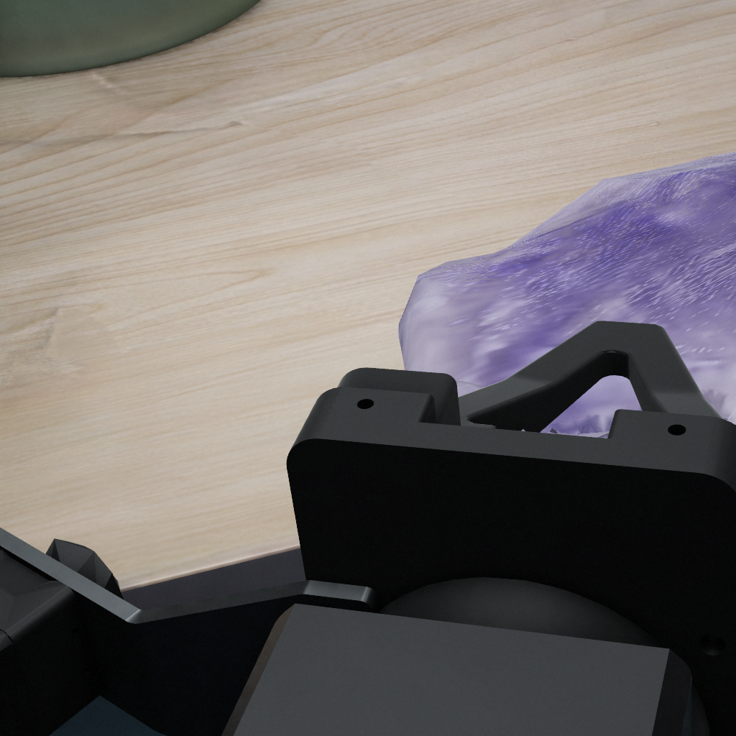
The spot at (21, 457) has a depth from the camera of 43 centimeters.
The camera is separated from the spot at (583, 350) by 32 centimeters.
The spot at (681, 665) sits 21 centimeters from the camera.
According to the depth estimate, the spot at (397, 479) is 24 centimeters from the camera.
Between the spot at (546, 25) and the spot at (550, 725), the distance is 44 centimeters.
